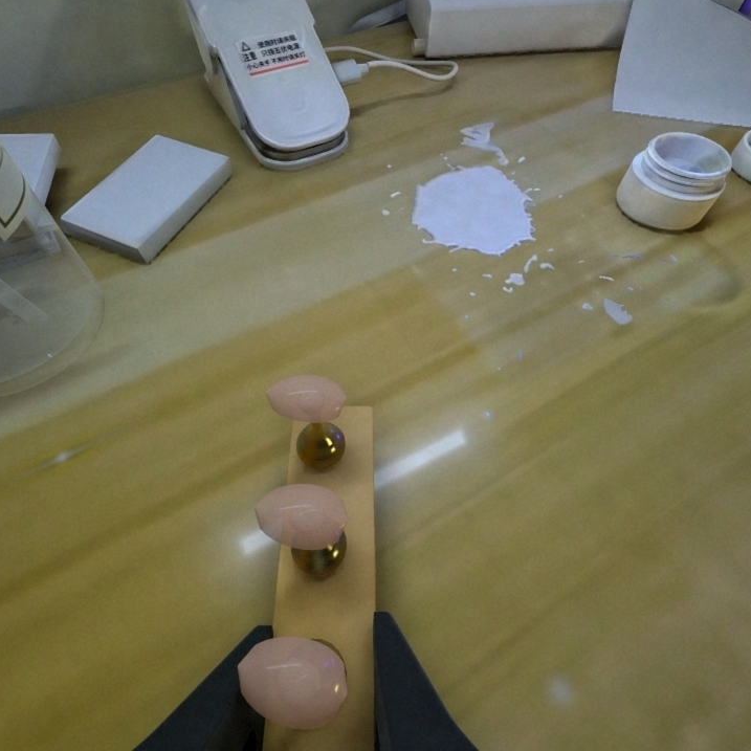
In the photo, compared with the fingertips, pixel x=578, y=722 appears lower.
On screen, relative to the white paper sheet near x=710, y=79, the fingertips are lower.
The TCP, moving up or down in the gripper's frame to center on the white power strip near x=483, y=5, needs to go 21.2 cm up.
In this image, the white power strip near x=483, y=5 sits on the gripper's right.
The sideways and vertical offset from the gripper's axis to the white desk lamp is 3.9 cm to the left and 16.9 cm up.
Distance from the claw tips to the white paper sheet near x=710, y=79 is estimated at 32.8 cm.
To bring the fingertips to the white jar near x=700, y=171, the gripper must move 14.4 cm to the right, 10.8 cm up and 12.0 cm forward.
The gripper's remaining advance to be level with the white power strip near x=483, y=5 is 20.5 cm.
